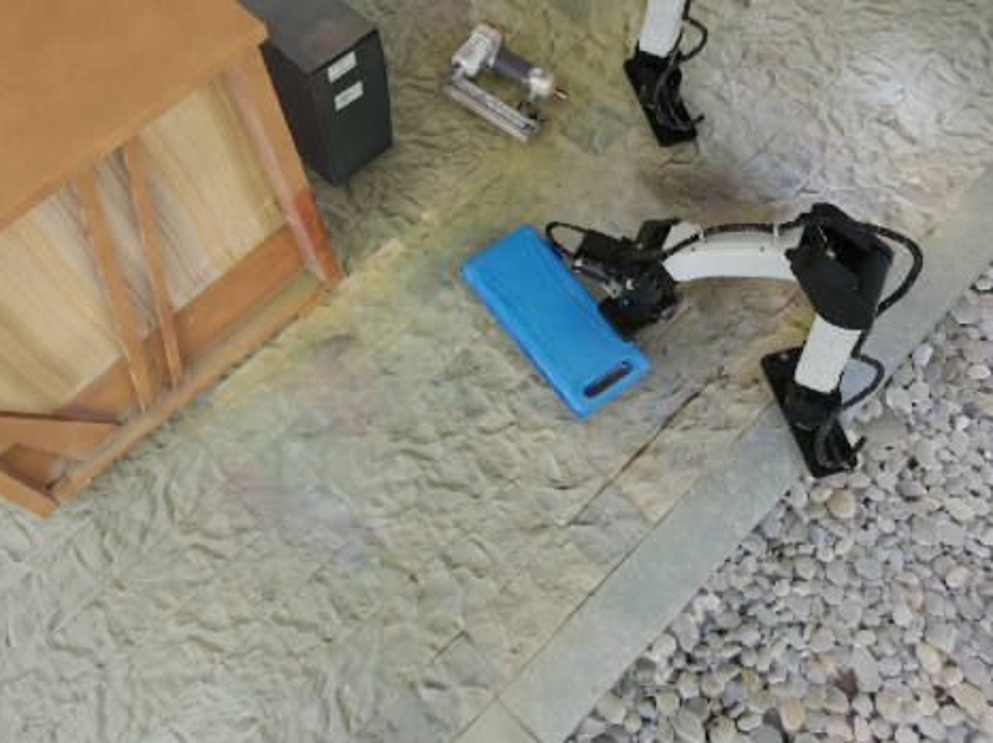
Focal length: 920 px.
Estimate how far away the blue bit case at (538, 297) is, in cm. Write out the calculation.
Real size ≈ 31.7 cm
Edges: (494, 243), (617, 394)
Apparent size = √((617 − 494)² + (394 − 243)²) = 195 px
Depth = focal length × real size / apparent size = 920 × 31.7 / 195 = 149.6 cm
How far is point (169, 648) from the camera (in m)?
1.290
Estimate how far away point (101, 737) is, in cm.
124.2
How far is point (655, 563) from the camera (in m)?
1.308
